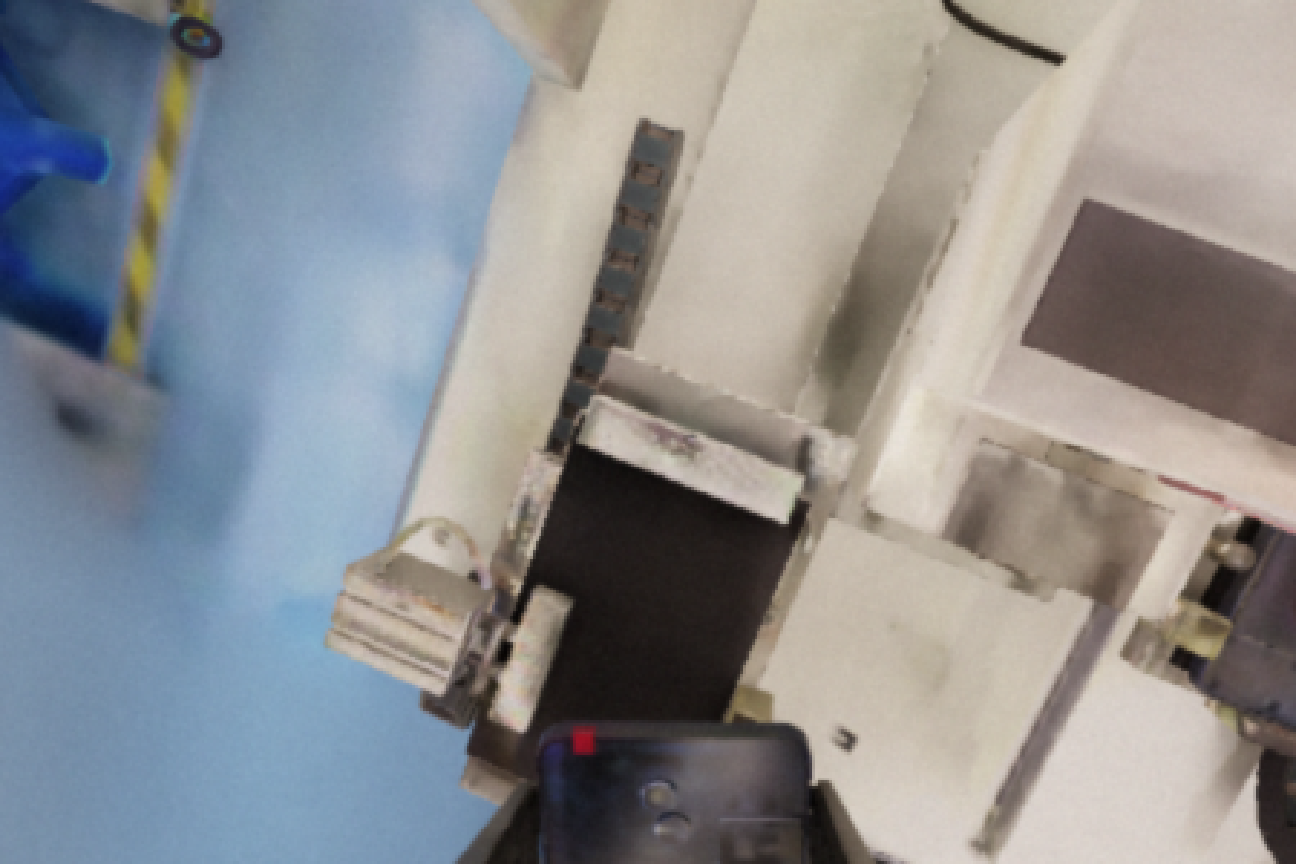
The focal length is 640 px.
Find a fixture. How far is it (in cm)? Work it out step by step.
Pixel: (684, 594)
Opposite edges: (478, 709), (823, 427)
Span in the image = sqrt((823 - 478)**2 + (709 - 427)**2) = 446 px
Actual span ~ 19.4 cm
Depth = focal length * actual span / span in the image = 640 * 19.4 / 446 = 27.8 cm
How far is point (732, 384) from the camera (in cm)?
32.5
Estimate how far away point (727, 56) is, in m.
0.324
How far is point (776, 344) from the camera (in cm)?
32.0
